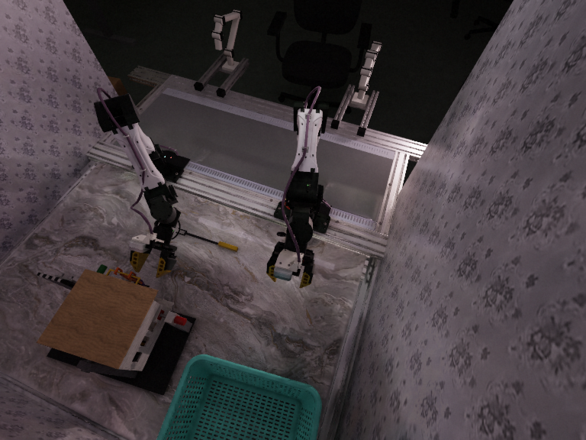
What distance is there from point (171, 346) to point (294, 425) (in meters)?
0.399

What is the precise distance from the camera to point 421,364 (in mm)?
418

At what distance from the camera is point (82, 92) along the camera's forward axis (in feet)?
3.558

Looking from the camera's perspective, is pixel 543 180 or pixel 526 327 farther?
pixel 543 180

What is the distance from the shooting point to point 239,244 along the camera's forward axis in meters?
0.992

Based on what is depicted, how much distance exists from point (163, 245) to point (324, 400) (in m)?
0.616

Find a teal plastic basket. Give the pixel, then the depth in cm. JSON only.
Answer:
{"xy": [284, 393], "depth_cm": 75.5}

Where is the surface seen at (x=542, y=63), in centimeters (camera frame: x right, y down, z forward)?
(31.7, -19.9, 36.3)

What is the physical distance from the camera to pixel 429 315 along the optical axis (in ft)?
1.461

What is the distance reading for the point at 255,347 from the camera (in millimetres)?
832

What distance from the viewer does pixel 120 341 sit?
64.4cm

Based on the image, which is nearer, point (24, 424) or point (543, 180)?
point (543, 180)

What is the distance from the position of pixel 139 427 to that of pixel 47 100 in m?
1.070

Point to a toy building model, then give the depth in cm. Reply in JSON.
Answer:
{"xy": [123, 308], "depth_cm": 67.8}

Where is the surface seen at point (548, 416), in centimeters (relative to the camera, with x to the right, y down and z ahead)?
(17.6, 13.5, 19.7)

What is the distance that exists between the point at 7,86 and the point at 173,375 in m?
0.991

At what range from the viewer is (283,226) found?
1.062m

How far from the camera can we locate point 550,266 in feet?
0.787

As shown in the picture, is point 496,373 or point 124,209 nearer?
point 496,373
